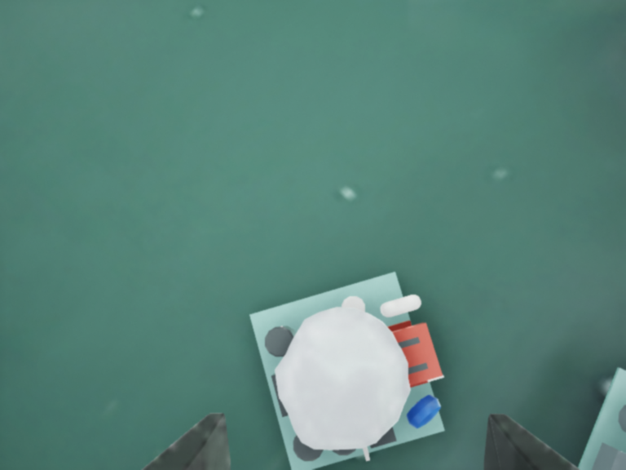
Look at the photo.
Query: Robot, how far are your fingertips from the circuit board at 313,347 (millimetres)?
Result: 34 mm.
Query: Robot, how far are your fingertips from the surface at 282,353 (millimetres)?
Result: 43 mm.
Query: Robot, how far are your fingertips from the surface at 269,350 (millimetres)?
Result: 45 mm.
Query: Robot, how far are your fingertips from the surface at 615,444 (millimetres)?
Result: 67 mm.
